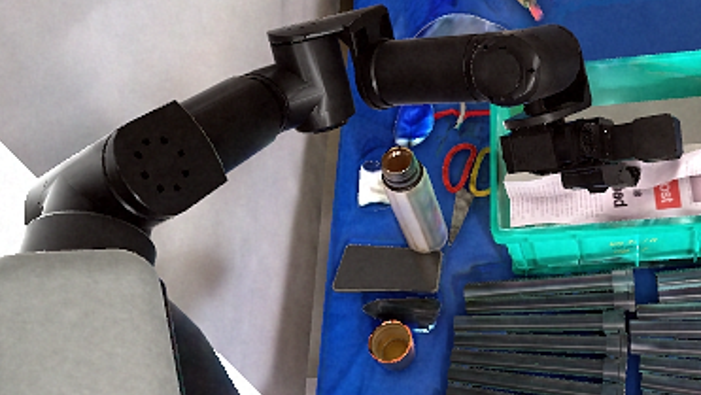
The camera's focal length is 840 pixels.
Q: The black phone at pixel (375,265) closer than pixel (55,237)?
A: no
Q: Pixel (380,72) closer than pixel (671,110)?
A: yes
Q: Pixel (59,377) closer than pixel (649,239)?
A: yes
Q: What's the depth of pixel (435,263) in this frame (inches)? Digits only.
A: 51.8
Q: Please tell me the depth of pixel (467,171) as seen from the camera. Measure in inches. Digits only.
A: 54.8
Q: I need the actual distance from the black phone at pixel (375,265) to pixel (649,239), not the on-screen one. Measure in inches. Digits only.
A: 16.9
